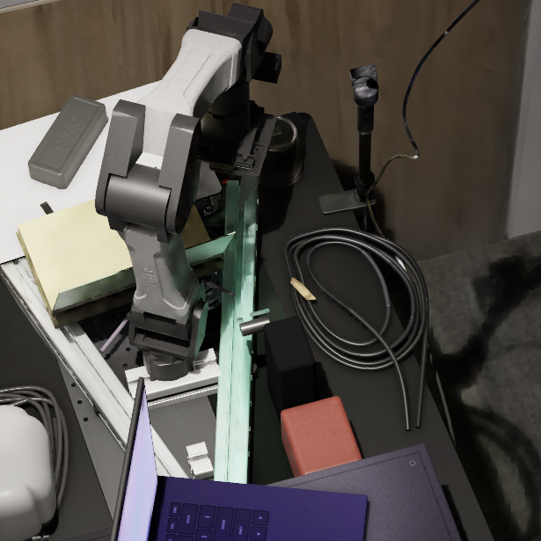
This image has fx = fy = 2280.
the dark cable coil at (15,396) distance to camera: 8.9ft.
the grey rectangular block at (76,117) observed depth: 9.4ft.
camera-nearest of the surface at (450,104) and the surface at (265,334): The surface at (265,334).
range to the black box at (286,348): 8.5ft.
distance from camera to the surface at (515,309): 12.9ft.
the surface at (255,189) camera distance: 9.3ft.
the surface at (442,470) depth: 8.7ft.
